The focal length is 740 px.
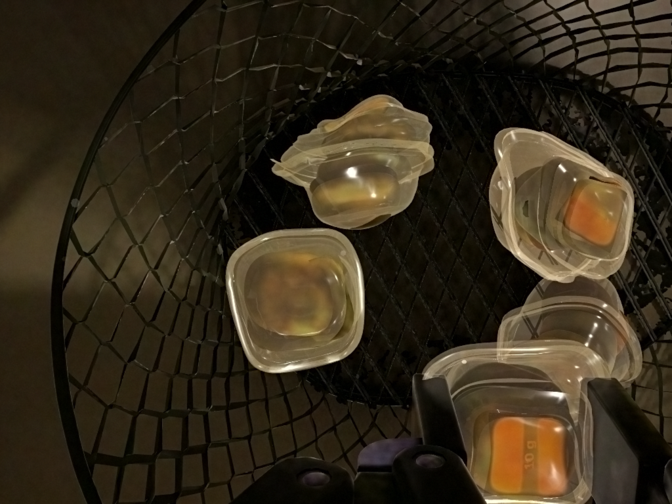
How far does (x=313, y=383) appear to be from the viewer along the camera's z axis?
255mm

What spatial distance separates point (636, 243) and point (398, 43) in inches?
4.31

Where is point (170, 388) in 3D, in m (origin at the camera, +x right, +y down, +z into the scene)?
(-0.040, 0.033, 0.182)

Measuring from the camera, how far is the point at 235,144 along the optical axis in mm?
189

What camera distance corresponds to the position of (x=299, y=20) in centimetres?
23.5

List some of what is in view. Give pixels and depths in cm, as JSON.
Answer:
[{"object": "black wire basket", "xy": [257, 185], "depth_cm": 24.0}, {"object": "small plastic container", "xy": [355, 191], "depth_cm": 20.1}]

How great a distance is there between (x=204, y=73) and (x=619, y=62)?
13.2cm

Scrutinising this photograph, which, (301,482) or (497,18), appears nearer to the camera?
(301,482)

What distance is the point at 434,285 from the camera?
0.25 m

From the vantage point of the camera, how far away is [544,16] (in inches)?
7.53

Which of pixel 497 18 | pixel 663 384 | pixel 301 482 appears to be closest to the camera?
pixel 301 482

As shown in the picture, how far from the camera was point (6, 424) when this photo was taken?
266 mm

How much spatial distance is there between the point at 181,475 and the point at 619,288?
15.7 centimetres

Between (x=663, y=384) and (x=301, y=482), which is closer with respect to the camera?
(x=301, y=482)

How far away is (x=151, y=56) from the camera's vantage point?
0.13m

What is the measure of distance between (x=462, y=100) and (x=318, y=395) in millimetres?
111

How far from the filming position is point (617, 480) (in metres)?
0.14

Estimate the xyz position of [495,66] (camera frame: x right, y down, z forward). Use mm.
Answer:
(50, -58, 232)
